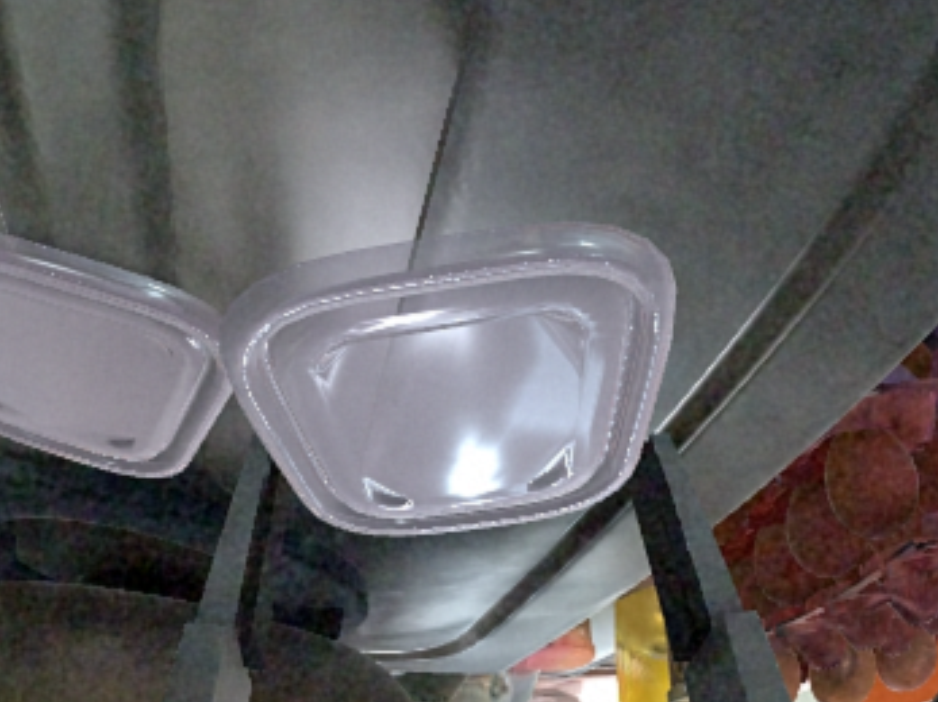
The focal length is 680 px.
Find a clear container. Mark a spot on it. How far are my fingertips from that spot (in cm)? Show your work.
Where the fingertips would meet: pixel (463, 463), depth ≈ 13.7 cm
Clear container: pixel (350, 355), depth ≈ 10.3 cm
Forward = object depth - fingertip depth = 10.3 - 13.7 = -3.4 cm
Right of the fingertips ≈ -2.0 cm
Down from the fingertips ≈ -2.3 cm
Total distance = √(forward² + right² + down²) = √((-3.4)² + (-2.0)² + (-2.3)²) = 4.6 cm
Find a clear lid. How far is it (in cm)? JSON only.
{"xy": [85, 344], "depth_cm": 13.7}
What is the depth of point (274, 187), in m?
0.106
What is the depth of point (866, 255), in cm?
11.0
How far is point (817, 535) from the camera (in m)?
0.266
